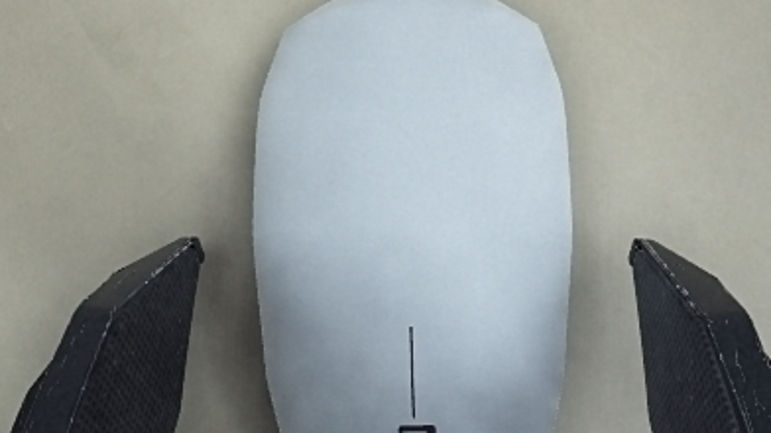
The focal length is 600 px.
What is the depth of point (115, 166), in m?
0.127
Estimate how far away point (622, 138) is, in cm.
13.0
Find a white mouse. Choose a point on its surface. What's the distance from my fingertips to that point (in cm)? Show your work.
Where the fingertips would meet: pixel (411, 249), depth ≈ 10.6 cm
White mouse: pixel (437, 154), depth ≈ 10.2 cm
Ahead = object depth - fingertip depth = 10.2 - 10.6 = -0.4 cm
Right of the fingertips ≈ 0.5 cm
Down from the fingertips ≈ -1.7 cm
Straight-line distance = √(ahead² + right² + down²) = √((-0.4)² + 0.5² + (-1.7)²) = 1.8 cm
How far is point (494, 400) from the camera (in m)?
0.104
